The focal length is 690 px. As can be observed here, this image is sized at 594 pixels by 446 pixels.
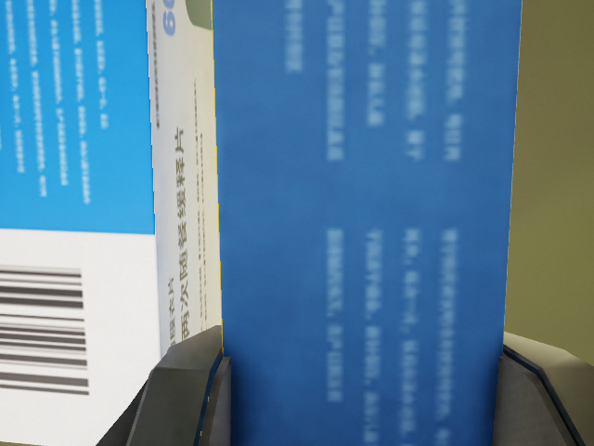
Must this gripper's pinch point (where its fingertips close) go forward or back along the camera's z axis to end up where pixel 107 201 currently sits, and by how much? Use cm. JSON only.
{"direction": "forward", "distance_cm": 3.7}

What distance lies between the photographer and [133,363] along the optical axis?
0.156 m

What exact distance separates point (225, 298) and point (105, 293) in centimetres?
7.2

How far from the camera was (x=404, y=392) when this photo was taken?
3.66 inches

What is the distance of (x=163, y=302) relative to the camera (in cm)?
15.5

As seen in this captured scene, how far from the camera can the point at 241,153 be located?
3.39 inches

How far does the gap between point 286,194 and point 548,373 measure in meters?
0.038

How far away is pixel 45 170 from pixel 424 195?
0.095 metres

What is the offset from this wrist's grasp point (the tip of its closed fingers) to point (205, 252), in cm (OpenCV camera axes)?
(-3.3, -1.0, 7.5)

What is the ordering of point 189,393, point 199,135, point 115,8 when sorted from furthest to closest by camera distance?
point 199,135, point 115,8, point 189,393

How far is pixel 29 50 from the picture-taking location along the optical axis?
0.477 ft

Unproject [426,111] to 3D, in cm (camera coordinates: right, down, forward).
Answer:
(1.6, -1.4, 8.5)

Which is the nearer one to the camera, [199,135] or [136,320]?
[136,320]

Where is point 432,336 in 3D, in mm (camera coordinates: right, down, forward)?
(18, 15, 91)

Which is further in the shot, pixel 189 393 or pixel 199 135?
pixel 199 135

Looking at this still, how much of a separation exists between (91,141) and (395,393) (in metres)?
0.089

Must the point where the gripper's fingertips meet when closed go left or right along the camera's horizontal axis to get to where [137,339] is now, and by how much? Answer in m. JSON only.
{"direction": "left", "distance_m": 0.044}

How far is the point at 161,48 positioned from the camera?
14.9 centimetres

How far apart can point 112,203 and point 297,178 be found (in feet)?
0.243

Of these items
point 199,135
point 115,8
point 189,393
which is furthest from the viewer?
point 199,135

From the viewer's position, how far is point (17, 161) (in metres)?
0.151

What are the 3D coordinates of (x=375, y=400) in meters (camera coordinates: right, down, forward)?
(0.011, 0.024, 0.093)

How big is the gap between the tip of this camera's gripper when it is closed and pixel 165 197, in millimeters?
61

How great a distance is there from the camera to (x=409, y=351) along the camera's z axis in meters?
0.092

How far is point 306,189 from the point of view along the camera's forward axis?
0.286 feet

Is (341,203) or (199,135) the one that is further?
(199,135)

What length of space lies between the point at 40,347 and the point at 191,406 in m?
0.097
